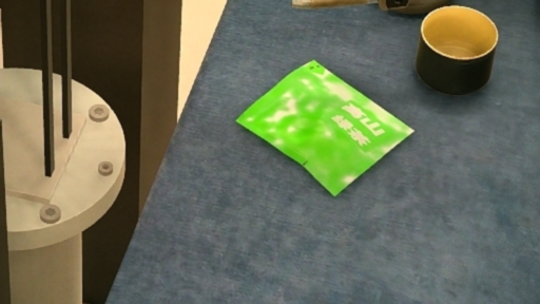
**Question:** How far away from the viewer does the spot at pixel (396, 106) sit, in m? Roughly is fine.
**Answer:** 1.4

**Question:** i need the depth for the black cup at pixel (460, 33)
[m] Roughly is fine.
**Answer:** 1.5

**Question:** the green packet at pixel (343, 124) further than 0.7 m from cam
**Answer:** Yes

**Question:** Range to the spot at pixel (244, 53), in m? Roughly is fine.
**Answer:** 1.5

**Question:** Distance from the spot at pixel (236, 292) to the black cup at pixel (460, 33), in m? Roughly is fine.
**Answer:** 0.3

**Question:** I want to know how far the spot at pixel (477, 189) is from the camera. [m] Roughly is fine.
**Answer:** 1.4

**Question:** How far away does the spot at pixel (172, 3) sit from the point where this was shot, in m? Roughly is fine.
**Answer:** 1.9

